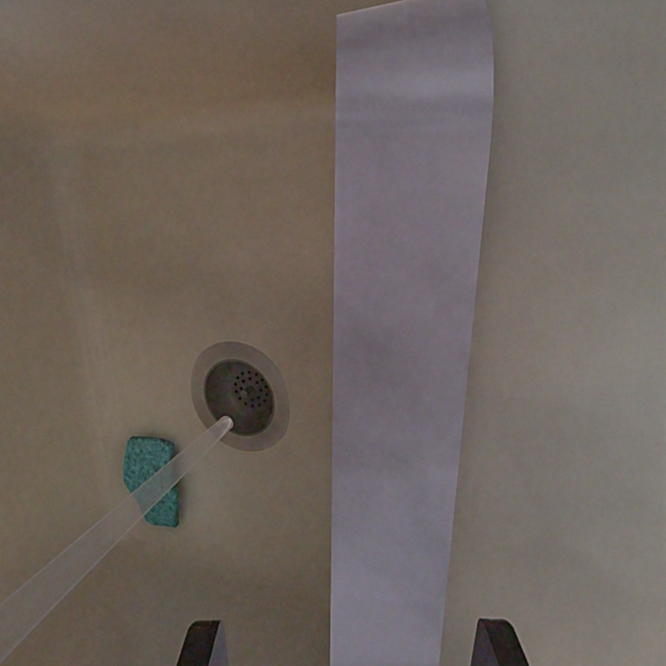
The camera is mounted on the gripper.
Which has the larger depth value, the long flat board at pixel <443, 67> or the spot at <24, 260>?
[1] the spot at <24, 260>
[2] the long flat board at pixel <443, 67>

[1] the spot at <24, 260>

Which has the larger depth value, the spot at <242, 216> or the spot at <474, 254>?
[1] the spot at <474, 254>
[2] the spot at <242, 216>

[2] the spot at <242, 216>

Which has the larger depth value, the spot at <384, 524> or the spot at <30, 460>?
[1] the spot at <30, 460>
[2] the spot at <384, 524>

[1] the spot at <30, 460>

